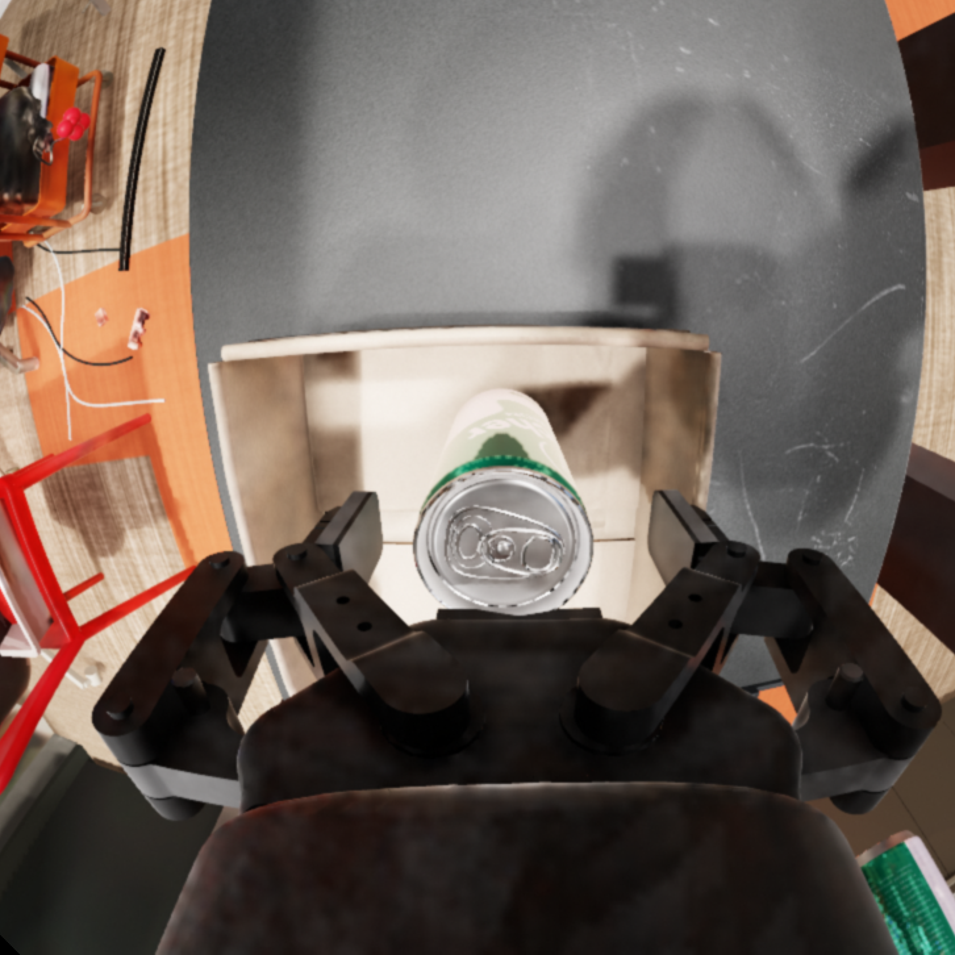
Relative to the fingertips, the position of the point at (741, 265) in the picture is higher.
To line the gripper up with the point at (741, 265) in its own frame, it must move 93 millimeters up.
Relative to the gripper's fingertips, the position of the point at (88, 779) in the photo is lower.
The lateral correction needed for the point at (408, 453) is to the left.
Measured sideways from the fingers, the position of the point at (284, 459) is 109 millimeters left.
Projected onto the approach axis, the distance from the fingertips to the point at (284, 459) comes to 61 millimeters.
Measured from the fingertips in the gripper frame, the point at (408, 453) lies 55 millimeters left, 13 millimeters down and 99 millimeters forward.
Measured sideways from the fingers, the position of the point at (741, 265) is 129 millimeters right.
